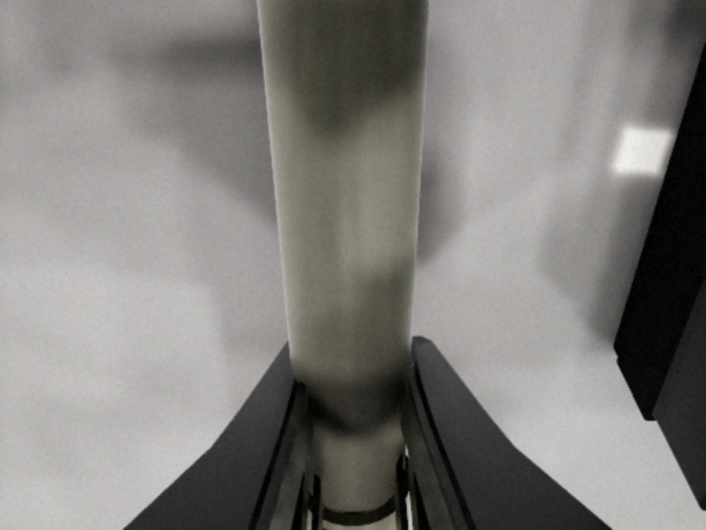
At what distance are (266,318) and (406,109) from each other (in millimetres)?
71

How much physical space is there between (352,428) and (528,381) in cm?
6.3

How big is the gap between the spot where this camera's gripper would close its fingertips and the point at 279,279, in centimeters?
2.6

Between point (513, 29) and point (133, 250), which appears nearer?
point (513, 29)

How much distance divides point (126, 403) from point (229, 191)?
62mm

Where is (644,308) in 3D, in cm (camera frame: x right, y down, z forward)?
(5.3, 0.8, 11.2)

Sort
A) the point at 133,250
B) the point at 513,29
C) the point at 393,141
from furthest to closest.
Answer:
the point at 133,250 > the point at 513,29 > the point at 393,141

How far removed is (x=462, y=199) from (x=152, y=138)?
5.3cm

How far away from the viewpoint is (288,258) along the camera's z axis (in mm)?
73

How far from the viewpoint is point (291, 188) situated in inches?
2.60

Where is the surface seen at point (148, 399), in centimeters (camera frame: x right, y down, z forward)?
(-4.6, 3.0, 13.8)

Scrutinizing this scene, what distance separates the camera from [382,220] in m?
0.067

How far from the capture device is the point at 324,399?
82 mm

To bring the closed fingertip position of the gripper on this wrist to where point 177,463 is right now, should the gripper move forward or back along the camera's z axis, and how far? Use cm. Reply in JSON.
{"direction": "forward", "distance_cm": 4.9}

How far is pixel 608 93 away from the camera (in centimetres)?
9.7

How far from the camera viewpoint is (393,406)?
8.5cm

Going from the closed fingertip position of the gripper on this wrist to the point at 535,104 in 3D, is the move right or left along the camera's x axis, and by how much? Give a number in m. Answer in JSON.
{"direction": "right", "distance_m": 0.029}

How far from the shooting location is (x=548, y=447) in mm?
147

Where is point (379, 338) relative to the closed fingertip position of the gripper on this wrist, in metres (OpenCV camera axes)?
(0.003, -0.008, -0.026)

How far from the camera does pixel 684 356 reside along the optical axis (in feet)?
0.326

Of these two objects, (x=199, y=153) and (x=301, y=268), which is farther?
(x=199, y=153)

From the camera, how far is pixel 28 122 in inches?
3.93

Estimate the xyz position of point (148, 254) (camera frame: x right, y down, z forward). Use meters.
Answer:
(-0.038, -0.002, 0.115)

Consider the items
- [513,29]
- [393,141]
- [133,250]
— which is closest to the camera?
[393,141]

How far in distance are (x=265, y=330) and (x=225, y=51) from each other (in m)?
0.056

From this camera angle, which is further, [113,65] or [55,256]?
[55,256]
